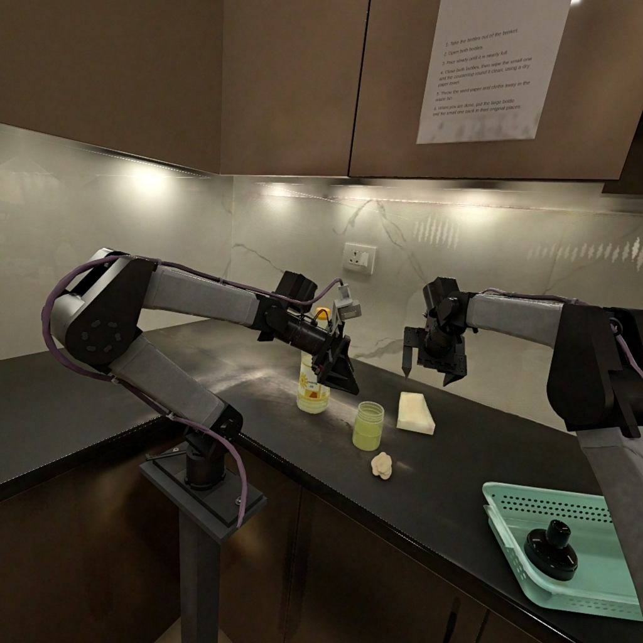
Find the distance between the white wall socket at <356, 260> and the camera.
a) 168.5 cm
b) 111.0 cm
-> b
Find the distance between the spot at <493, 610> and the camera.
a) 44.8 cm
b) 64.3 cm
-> a
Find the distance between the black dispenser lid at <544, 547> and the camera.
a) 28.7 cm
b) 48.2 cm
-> b
